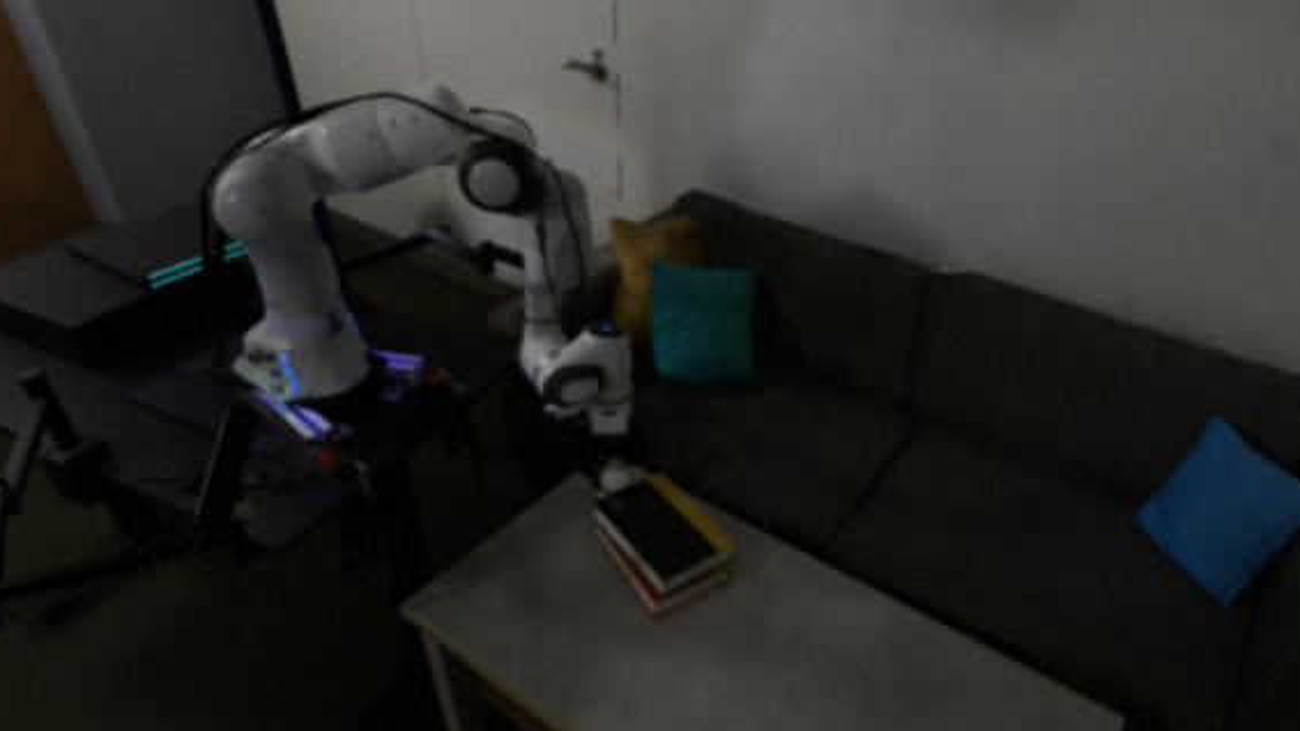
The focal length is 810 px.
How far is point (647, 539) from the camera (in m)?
1.47
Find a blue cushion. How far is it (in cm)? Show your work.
Location: (1239, 534)
Edges: (1182, 568), (1269, 460)
Span in the image = √((1269 − 1182)² + (568 − 460)²) = 139 px
Physical span ≈ 25.7 cm
Depth = focal length × physical span ÷ span in the image = 810 × 25.7 ÷ 139 = 149.8 cm
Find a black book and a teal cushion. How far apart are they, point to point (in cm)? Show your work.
Black book: at (673, 532), depth ≈ 148.6 cm
Teal cushion: at (702, 325), depth ≈ 196.6 cm
Gap in the image plane ≈ 43.1 cm
Depth gap = 196.6 − 148.6 = 48.0 cm
Total distance = √(gap in the image plane² + depth gap²) = √(43.1² + 48.0²) = 64.5 cm
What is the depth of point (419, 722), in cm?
173.8
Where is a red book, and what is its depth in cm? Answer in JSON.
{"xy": [654, 605], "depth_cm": 142.4}
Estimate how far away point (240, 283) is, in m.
1.68
